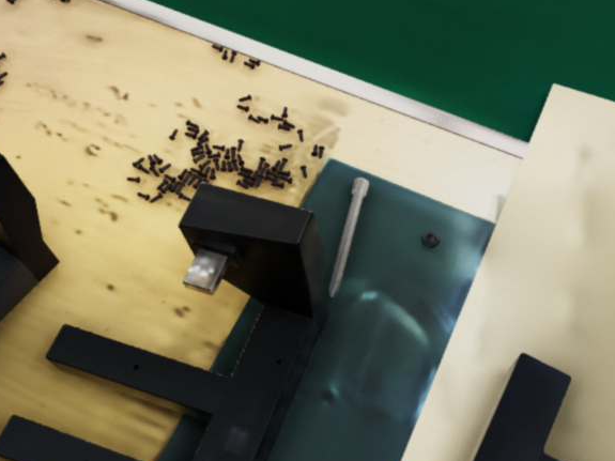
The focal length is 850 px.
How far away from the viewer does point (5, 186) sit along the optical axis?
0.337 metres

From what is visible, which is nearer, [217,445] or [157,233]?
[217,445]

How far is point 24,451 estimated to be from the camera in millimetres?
334

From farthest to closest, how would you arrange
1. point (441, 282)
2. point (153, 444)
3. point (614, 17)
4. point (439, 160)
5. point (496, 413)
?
point (614, 17)
point (439, 160)
point (441, 282)
point (153, 444)
point (496, 413)

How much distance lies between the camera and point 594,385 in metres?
0.346

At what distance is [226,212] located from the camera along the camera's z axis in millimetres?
314

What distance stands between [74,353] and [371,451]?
0.414 feet

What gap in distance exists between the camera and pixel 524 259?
0.375 metres

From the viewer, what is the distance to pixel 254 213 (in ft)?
1.023

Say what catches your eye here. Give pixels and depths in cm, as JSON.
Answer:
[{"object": "dark rack", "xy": [525, 398], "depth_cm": 32.3}, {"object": "thin grey rod", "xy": [350, 228], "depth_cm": 38.2}]

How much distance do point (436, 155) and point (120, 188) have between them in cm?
15.0

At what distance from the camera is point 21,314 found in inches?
14.89

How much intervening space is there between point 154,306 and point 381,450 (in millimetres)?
116

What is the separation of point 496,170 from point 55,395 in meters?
0.220

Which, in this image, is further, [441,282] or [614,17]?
[614,17]

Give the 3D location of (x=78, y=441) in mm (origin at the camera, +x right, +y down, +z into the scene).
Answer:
(-87, 81, 333)

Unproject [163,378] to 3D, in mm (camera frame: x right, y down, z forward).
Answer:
(-57, 58, 341)

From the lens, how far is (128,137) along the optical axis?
1.377 feet
